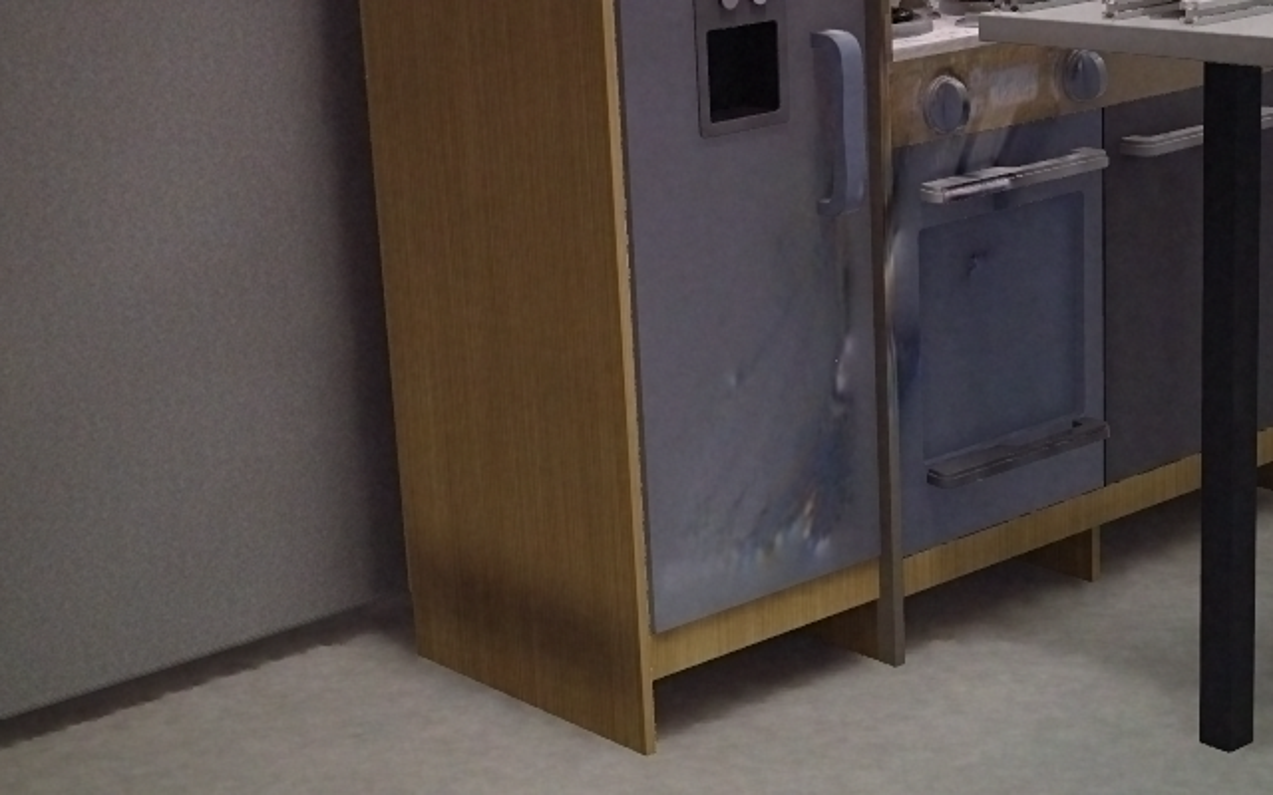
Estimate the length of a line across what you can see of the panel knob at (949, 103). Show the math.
Actual size ≈ 4.9 cm
Endpoints: (949, 78), (949, 130)
Size in the image = 130 − 78 = 52 px
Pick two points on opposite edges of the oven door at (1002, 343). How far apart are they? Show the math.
Actual size ≈ 40.0 cm
Endpoints: (998, 127), (1007, 520)
Size in the image = √((1007 − 998)² + (520 − 127)²) = 393 px
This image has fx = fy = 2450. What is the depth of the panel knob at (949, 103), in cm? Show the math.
Distance = focal length × actual size ÷ size in the image = 2450 × 4.9 ÷ 52 = 230.9 cm
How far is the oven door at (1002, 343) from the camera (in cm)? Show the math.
Distance = focal length × actual size ÷ size in the image = 2450 × 40.0 ÷ 393 = 249.4 cm
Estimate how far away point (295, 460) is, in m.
2.478
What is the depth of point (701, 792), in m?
2.155
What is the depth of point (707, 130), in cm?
214.6
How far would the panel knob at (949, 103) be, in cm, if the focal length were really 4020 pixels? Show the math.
Distance = focal length × actual size ÷ size in the image = 4020 × 4.9 ÷ 52 = 378.8 cm
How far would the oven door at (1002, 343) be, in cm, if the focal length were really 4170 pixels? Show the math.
Distance = focal length × actual size ÷ size in the image = 4170 × 40.0 ÷ 393 = 424.4 cm
